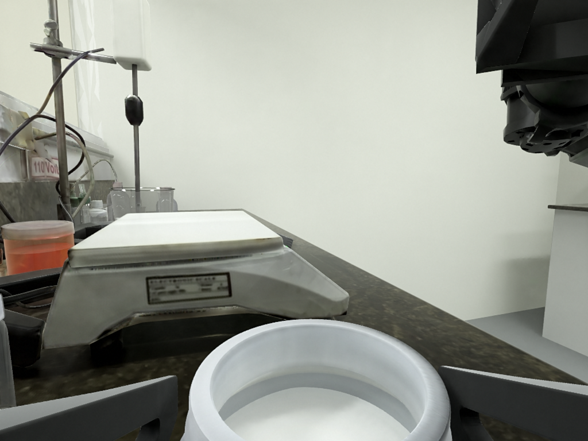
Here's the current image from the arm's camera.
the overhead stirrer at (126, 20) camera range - 67.3 cm
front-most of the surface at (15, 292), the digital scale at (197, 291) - the digital scale at (197, 291)
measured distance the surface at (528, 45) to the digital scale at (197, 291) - 29.7 cm
